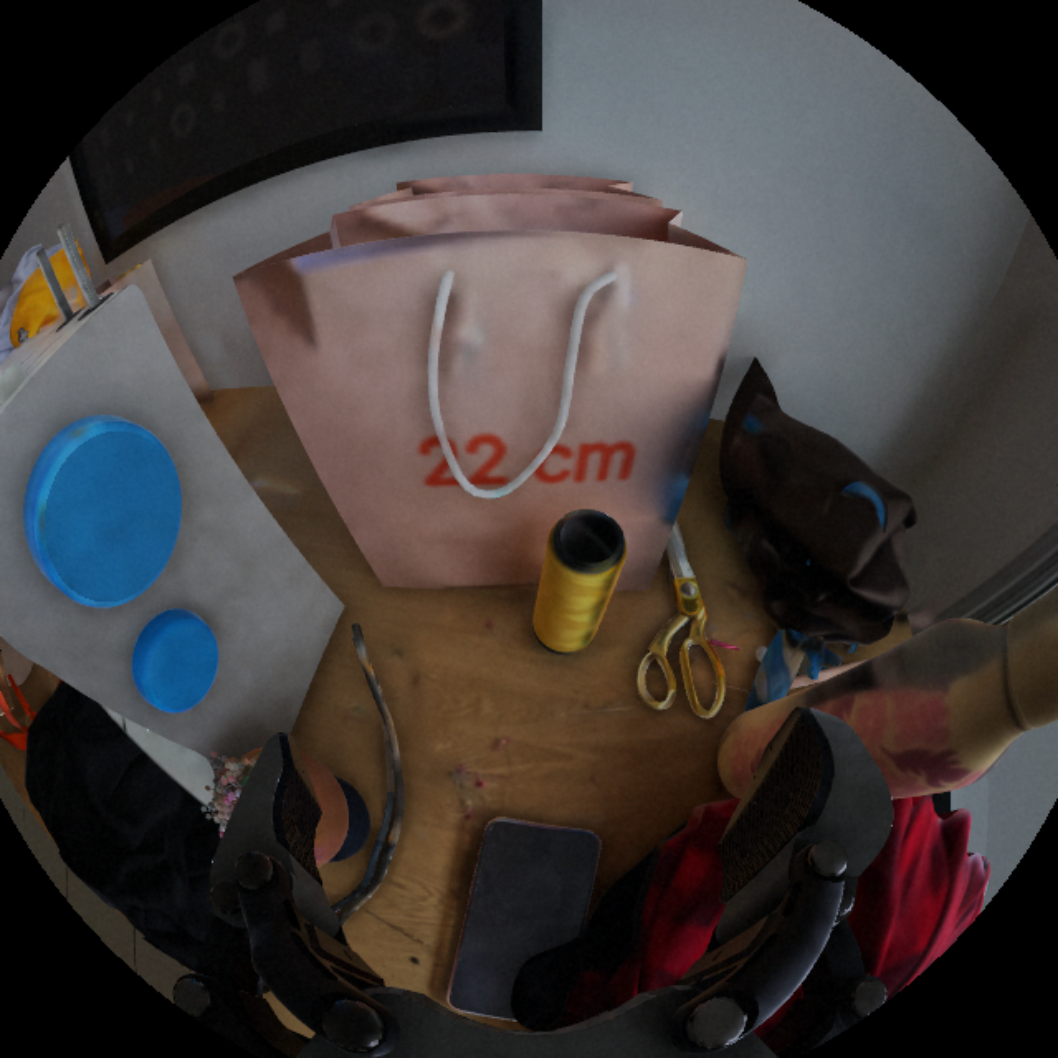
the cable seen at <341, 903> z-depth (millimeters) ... 179
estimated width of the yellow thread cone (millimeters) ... 41
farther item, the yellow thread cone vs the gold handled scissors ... gold handled scissors
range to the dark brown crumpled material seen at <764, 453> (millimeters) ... 332
